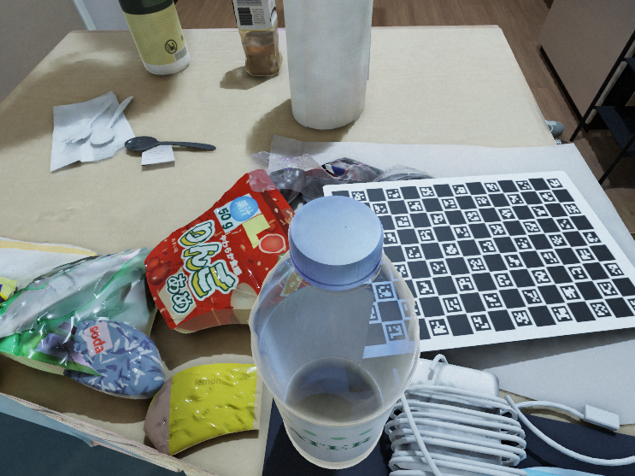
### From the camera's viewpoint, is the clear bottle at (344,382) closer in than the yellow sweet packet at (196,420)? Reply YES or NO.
YES

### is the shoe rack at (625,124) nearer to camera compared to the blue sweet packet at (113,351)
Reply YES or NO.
NO

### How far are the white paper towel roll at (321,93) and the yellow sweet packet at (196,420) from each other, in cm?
42.3 centimetres

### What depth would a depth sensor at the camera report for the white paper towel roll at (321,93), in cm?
53.0 centimetres

